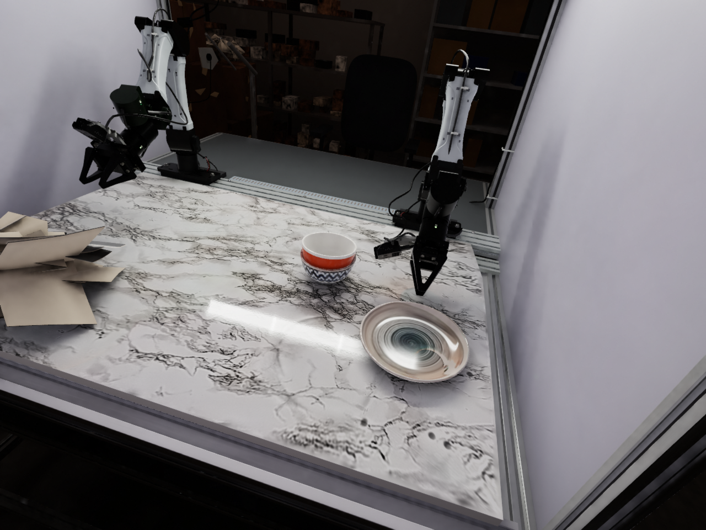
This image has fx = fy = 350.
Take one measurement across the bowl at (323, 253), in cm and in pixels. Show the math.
Actual size ≈ 11.1 cm
Edge pixels: (302, 250), (356, 250)
Size in the image = 356 - 302 = 54 px
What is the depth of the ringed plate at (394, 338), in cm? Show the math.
Actual size ≈ 19.4 cm
Edge pixels: (360, 324), (468, 360)
Size in the image = √((468 - 360)² + (360 - 324)²) = 114 px
Distance from the camera = focal length · actual size / size in the image = 350 · 19.4 / 114 = 59.6 cm
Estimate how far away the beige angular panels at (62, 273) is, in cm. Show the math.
Actual size ≈ 14.7 cm
Edge pixels: (62, 231), (62, 324)
Size in the image = 324 - 231 = 93 px
Distance from the camera = focal length · actual size / size in the image = 350 · 14.7 / 93 = 55.3 cm
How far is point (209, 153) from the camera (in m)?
1.410
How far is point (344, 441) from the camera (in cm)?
48.1
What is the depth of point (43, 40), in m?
0.887
